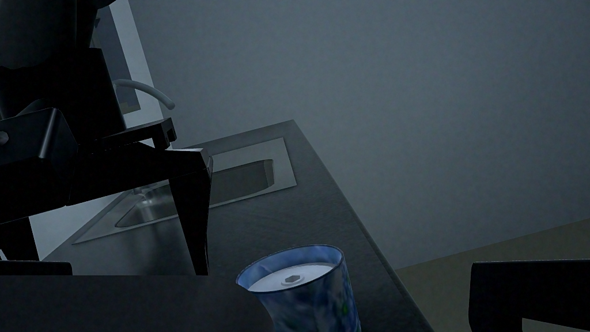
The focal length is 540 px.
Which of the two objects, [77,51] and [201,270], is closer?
[77,51]

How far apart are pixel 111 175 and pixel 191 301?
24.1cm

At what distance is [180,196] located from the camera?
27.0cm

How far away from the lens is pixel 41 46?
0.25m

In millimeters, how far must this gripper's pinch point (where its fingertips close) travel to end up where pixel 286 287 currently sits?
305

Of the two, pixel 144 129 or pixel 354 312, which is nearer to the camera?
pixel 144 129

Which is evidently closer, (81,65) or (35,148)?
(35,148)

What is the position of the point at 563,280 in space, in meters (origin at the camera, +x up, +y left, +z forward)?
(-0.017, -0.041, 0.082)

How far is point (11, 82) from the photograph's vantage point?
25.8 cm

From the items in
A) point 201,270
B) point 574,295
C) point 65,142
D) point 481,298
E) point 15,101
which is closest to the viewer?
point 574,295

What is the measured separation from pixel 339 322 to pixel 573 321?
0.34 m

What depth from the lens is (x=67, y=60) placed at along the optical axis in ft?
0.86

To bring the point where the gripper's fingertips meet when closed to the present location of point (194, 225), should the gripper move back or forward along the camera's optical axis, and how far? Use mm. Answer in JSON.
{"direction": "forward", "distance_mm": 158}

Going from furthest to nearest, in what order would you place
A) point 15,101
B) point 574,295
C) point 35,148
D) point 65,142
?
point 15,101 → point 65,142 → point 35,148 → point 574,295

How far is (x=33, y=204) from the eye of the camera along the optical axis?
0.19m

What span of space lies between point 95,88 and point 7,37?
0.04m

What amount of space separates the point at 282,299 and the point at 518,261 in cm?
30.5

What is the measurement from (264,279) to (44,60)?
10.41 inches

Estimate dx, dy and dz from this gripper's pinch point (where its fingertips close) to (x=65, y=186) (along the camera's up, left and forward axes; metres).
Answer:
(0.021, 0.078, 0.075)

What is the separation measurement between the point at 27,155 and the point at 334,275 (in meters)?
0.26

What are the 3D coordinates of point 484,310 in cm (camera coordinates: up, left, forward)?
(-3.0, -3.9, 11.3)

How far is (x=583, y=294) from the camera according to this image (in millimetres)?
77

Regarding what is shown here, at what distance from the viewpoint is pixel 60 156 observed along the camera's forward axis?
0.657ft

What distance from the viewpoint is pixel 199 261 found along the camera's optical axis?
0.958 feet

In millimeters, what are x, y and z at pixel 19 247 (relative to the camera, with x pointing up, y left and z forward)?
(-47, 158, 311)

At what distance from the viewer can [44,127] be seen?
0.20 metres

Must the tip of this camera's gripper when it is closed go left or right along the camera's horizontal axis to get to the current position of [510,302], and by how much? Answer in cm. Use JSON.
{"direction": "right", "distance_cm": 4.5}
